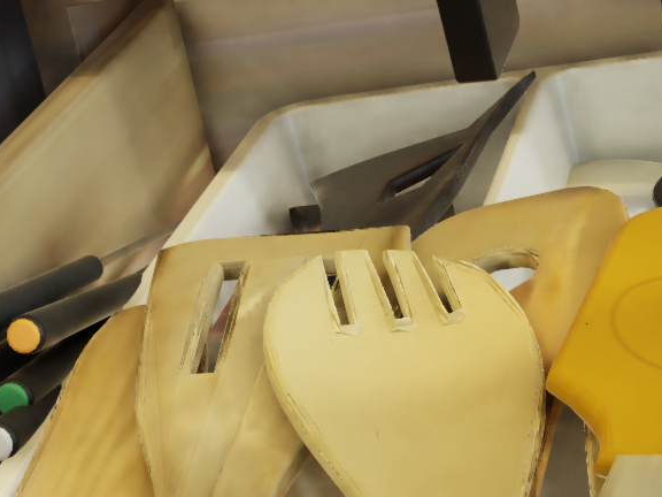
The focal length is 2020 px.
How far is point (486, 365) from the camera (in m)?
0.45
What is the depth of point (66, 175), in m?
0.60
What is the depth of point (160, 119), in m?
0.68
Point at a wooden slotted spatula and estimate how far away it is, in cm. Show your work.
Pixel: (397, 422)
Opposite edges: (267, 373), (544, 373)
Size in the image = 544 − 267 = 277 px
Real size ≈ 6.1 cm
Depth = focal length × real size / size in the image = 2020 × 6.1 / 277 = 44.5 cm
